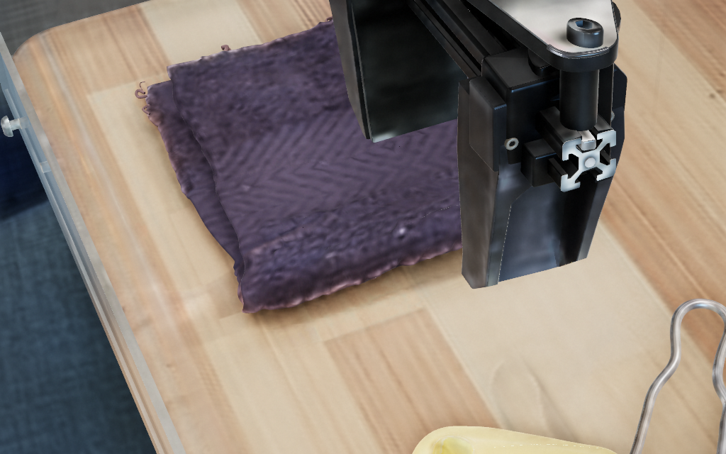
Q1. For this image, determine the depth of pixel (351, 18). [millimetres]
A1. About 336 mm.

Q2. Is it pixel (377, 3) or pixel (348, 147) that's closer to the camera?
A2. Pixel (377, 3).

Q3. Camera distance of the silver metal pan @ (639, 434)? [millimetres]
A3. About 383 mm.

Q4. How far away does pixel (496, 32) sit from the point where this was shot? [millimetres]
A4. About 305 mm.

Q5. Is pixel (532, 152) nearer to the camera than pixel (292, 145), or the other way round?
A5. Pixel (532, 152).

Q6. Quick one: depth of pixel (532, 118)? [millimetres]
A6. About 281 mm.

